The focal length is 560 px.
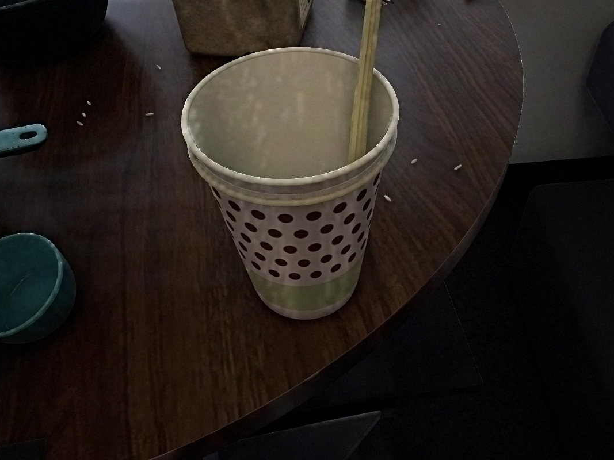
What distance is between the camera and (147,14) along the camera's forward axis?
0.539 meters

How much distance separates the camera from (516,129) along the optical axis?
39.1 centimetres

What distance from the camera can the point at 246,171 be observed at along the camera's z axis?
29.0 centimetres

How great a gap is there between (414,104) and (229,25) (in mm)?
164

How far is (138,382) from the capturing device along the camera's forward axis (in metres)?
0.290

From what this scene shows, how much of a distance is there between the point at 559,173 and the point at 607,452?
90.6 centimetres

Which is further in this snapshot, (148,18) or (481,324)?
(481,324)

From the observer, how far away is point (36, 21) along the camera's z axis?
1.469 feet

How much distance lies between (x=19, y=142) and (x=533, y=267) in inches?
47.68

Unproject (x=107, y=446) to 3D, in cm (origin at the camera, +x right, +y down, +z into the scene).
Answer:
(-9.7, 10.5, 26.9)

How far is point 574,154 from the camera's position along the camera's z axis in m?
1.635

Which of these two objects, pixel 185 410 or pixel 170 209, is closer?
pixel 185 410

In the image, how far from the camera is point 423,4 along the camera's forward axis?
50.8 centimetres

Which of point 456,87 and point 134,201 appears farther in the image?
point 456,87

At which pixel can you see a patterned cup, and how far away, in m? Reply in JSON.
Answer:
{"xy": [321, 275], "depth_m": 0.266}

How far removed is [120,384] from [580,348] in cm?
102.5

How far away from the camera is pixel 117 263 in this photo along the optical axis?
13.47 inches

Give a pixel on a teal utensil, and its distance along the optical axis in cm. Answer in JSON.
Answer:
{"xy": [31, 274], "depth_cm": 33.0}

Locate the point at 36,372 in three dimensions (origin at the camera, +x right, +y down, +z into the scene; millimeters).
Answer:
(-146, 77, 298)
